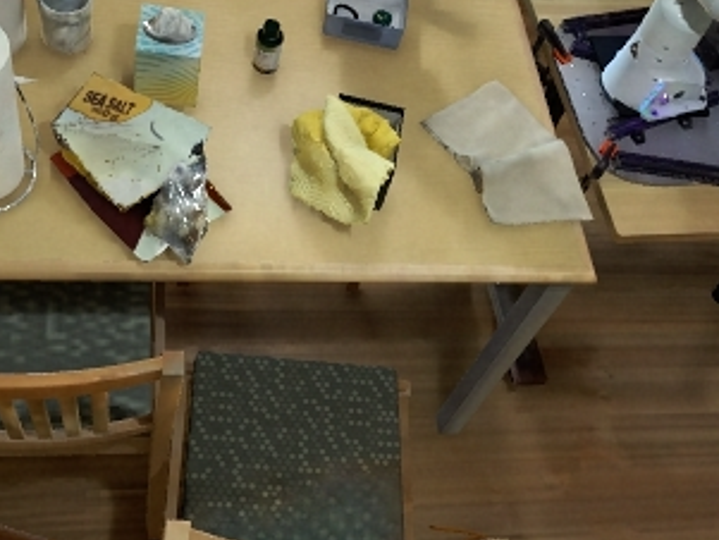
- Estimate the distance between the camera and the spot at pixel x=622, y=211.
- about 1.90 metres
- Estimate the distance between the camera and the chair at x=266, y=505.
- about 1.74 metres
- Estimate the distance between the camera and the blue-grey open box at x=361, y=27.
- about 1.90 metres
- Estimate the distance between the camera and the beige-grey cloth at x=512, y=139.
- about 1.88 metres
